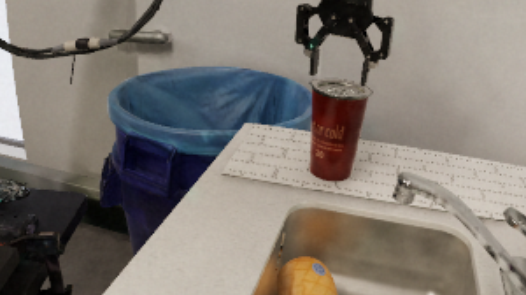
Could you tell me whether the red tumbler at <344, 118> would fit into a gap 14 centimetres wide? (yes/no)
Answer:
Yes.
